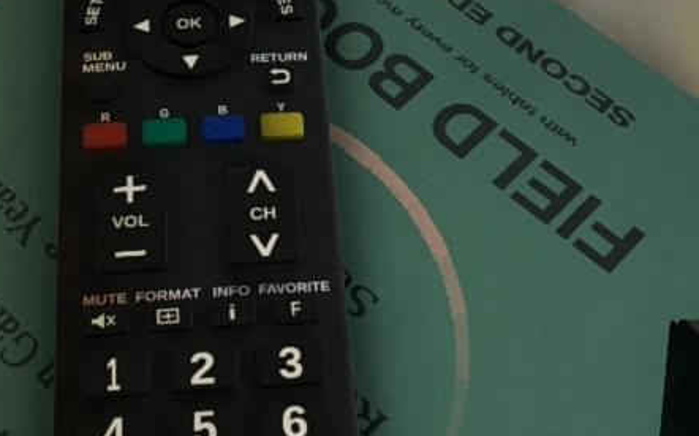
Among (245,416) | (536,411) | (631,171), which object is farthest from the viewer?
(631,171)

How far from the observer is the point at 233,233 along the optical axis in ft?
0.680

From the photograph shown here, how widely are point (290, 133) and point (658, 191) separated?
7.4 cm

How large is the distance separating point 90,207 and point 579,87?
10.3 centimetres

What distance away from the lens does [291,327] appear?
7.91 inches

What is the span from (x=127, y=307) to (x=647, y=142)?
0.109 m

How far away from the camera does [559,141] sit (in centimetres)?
24.2

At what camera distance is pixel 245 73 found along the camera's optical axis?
0.739 ft

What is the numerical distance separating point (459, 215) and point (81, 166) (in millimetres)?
72

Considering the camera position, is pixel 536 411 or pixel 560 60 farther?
pixel 560 60

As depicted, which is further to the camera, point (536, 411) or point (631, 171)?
point (631, 171)

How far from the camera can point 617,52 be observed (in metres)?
0.253

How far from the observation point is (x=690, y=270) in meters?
0.229

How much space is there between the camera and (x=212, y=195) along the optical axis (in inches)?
8.36

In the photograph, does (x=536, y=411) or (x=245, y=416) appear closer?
(x=245, y=416)

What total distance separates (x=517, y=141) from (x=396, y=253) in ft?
0.117

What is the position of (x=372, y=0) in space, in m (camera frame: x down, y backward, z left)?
(-0.046, -0.257, -0.005)

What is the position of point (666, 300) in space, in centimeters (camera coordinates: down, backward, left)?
(1.6, -22.6, -5.9)

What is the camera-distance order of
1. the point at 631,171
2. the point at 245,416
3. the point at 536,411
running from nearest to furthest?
the point at 245,416, the point at 536,411, the point at 631,171

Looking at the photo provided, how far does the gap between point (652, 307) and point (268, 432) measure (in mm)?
79

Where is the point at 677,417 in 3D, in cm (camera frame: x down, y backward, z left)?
(1.9, -11.5, -3.1)

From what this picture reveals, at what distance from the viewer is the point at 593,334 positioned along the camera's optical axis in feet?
0.728

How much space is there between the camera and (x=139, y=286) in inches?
8.00
